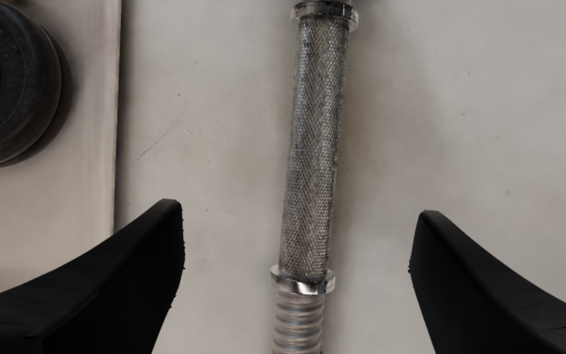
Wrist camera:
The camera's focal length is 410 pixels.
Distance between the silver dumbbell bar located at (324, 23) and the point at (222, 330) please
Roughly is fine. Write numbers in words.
seventeen centimetres

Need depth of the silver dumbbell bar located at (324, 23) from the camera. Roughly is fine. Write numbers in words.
nineteen centimetres

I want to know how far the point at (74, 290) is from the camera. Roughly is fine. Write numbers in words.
eight centimetres

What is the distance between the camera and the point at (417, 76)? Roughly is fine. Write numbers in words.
twenty-four centimetres

